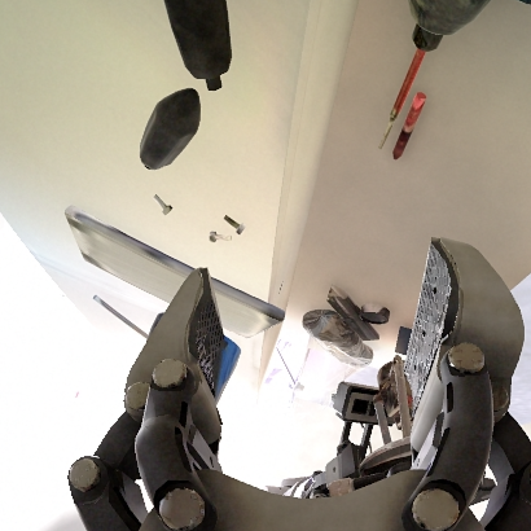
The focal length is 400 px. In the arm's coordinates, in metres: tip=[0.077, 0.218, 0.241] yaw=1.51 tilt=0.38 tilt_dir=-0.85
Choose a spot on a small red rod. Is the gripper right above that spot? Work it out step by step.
Small red rod: pixel (417, 110)
Where the gripper would land: (392, 23)
Gap right in the picture ~ 0.026 m
Gap up in the picture ~ -0.064 m
Picture right, in the arm's axes = (cos(yaw), sin(yaw)) = (cos(1.51), sin(1.51)) = (0.061, 0.998)
Picture up, in the arm's axes = (-sin(yaw), cos(yaw)) = (-0.998, 0.061)
Move = gap right * picture right + gap up * picture up = 0.026 * (0.061, 0.998) + (-0.064) * (-0.998, 0.061) = (0.065, 0.022) m
Goal = tip + move = (0.077, 0.218) + (0.065, 0.022) = (0.142, 0.240) m
Length of the move = sqrt(0.065**2 + 0.022**2) = 0.069 m
Lined up (within 0.02 m)? 0.069 >= 0.02, so no
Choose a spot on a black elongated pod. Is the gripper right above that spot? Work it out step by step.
Black elongated pod: pixel (206, 34)
Where the gripper would land: (392, 23)
Gap right in the picture ~ -0.038 m
Gap up in the picture ~ 0.067 m (measured parallel to the ground, though from here the point appears below the landing spot)
Picture right, in the arm's axes = (cos(yaw), sin(yaw)) = (cos(1.51), sin(1.51)) = (0.061, 0.998)
Picture up, in the arm's axes = (-sin(yaw), cos(yaw)) = (-0.998, 0.061)
Move = gap right * picture right + gap up * picture up = -0.038 * (0.061, 0.998) + 0.067 * (-0.998, 0.061) = (-0.069, -0.034) m
Goal = tip + move = (0.077, 0.218) + (-0.069, -0.034) = (0.008, 0.184) m
Length of the move = sqrt((-0.069)**2 + (-0.034)**2) = 0.077 m
Lined up (within 0.02 m)? 0.077 >= 0.02, so no
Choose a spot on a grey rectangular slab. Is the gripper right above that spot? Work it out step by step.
Grey rectangular slab: pixel (150, 276)
Where the gripper would land: (392, 23)
Gap right in the picture ~ -0.141 m
Gap up in the picture ~ -0.129 m
Picture right, in the arm's axes = (cos(yaw), sin(yaw)) = (cos(1.51), sin(1.51)) = (0.061, 0.998)
Picture up, in the arm's axes = (-sin(yaw), cos(yaw)) = (-0.998, 0.061)
Move = gap right * picture right + gap up * picture up = -0.141 * (0.061, 0.998) + (-0.129) * (-0.998, 0.061) = (0.120, -0.149) m
Goal = tip + move = (0.077, 0.218) + (0.120, -0.149) = (0.197, 0.069) m
Length of the move = sqrt(0.120**2 + (-0.149)**2) = 0.191 m
Lined up (within 0.02 m)? 0.191 >= 0.02, so no
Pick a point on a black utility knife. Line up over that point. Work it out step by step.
Black utility knife: pixel (339, 303)
Where the gripper would land: (392, 23)
Gap right in the picture ~ -0.028 m
Gap up in the picture ~ -0.399 m
Picture right, in the arm's axes = (cos(yaw), sin(yaw)) = (cos(1.51), sin(1.51)) = (0.061, 0.998)
Picture up, in the arm's axes = (-sin(yaw), cos(yaw)) = (-0.998, 0.061)
Move = gap right * picture right + gap up * picture up = -0.028 * (0.061, 0.998) + (-0.399) * (-0.998, 0.061) = (0.396, -0.052) m
Goal = tip + move = (0.077, 0.218) + (0.396, -0.052) = (0.473, 0.166) m
Length of the move = sqrt(0.396**2 + (-0.052)**2) = 0.399 m
Lined up already (within 0.02 m)? 0.399 >= 0.02, so no
